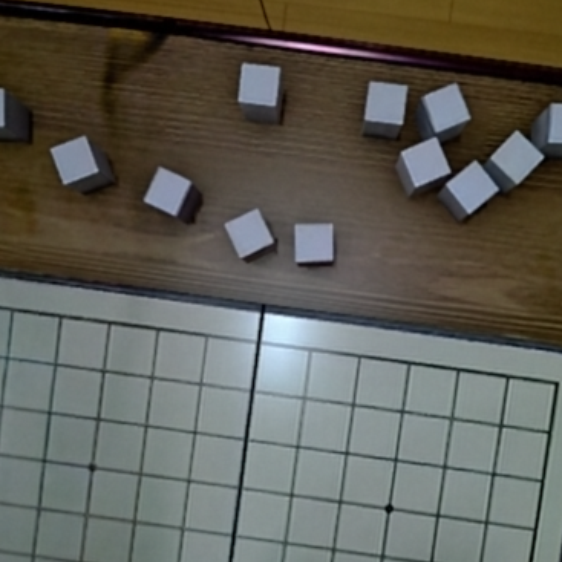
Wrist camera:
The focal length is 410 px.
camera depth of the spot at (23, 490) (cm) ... 12
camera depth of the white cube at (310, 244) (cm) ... 12
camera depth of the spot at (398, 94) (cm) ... 12
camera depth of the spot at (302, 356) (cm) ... 11
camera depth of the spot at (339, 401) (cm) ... 11
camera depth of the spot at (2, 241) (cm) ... 14
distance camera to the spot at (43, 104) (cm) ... 15
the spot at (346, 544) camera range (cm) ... 10
